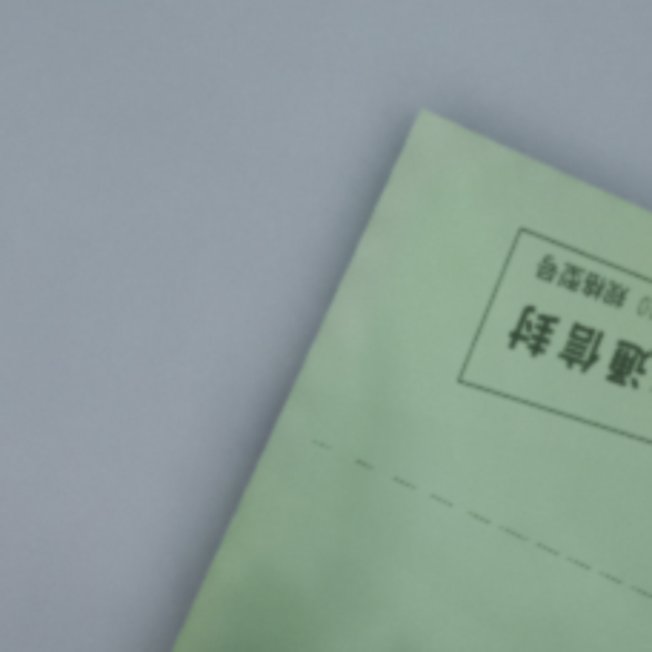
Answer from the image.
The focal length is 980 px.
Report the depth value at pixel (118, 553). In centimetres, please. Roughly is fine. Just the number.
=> 15
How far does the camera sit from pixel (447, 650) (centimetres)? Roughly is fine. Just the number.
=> 14
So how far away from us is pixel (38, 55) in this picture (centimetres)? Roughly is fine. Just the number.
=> 16
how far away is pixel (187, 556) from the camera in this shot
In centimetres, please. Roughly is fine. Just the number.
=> 15
